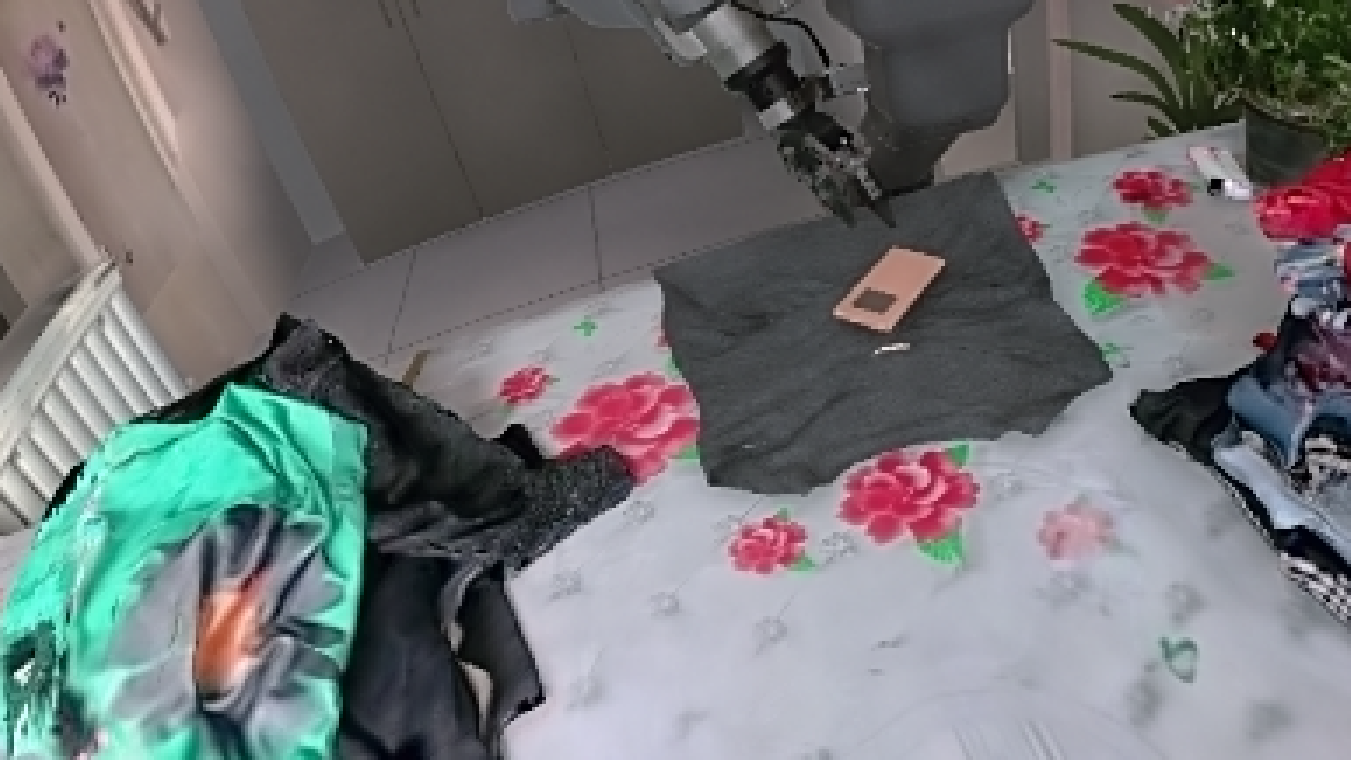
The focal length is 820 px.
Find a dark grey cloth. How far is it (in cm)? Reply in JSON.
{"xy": [841, 408], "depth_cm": 88.2}
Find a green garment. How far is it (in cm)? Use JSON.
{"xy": [145, 681], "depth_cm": 50.1}
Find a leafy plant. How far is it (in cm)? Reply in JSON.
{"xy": [1286, 64], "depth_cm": 87.7}
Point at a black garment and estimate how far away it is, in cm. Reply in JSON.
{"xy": [428, 495], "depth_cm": 80.9}
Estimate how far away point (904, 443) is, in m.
0.832
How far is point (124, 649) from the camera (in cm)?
50.1
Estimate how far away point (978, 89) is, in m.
1.154
